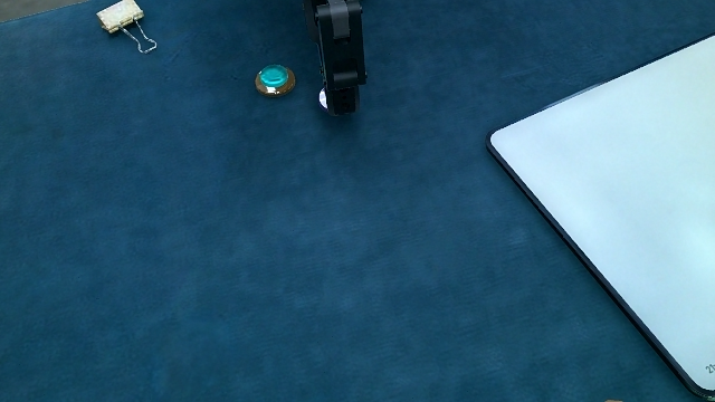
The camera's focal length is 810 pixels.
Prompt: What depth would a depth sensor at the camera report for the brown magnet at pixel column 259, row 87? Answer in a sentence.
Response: In camera coordinates, the brown magnet at pixel column 259, row 87 has a depth of 60.7 cm.

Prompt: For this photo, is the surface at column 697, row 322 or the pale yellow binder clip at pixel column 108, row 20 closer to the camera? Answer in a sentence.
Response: In the depth comparison of the surface at column 697, row 322 and the pale yellow binder clip at pixel column 108, row 20, the closer one is the surface at column 697, row 322.

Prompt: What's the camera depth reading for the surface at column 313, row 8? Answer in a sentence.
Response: From the viewpoint of this photo, the surface at column 313, row 8 is 50.6 cm away.

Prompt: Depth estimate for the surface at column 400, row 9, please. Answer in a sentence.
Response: From the lens, the surface at column 400, row 9 is about 66.3 cm away.

